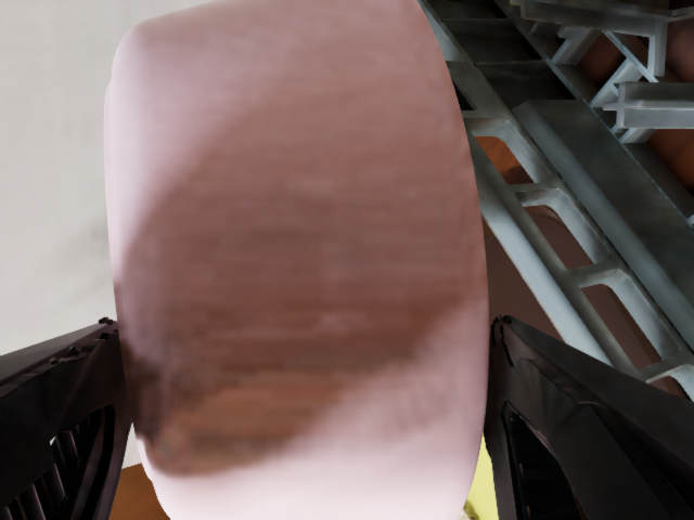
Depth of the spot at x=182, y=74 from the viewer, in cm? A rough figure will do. 9 cm
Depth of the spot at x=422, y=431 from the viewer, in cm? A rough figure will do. 8 cm
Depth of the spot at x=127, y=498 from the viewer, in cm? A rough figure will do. 104 cm
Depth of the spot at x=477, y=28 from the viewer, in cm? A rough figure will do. 30 cm
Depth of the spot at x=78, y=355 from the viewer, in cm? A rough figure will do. 8 cm
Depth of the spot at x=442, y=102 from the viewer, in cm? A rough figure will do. 8 cm
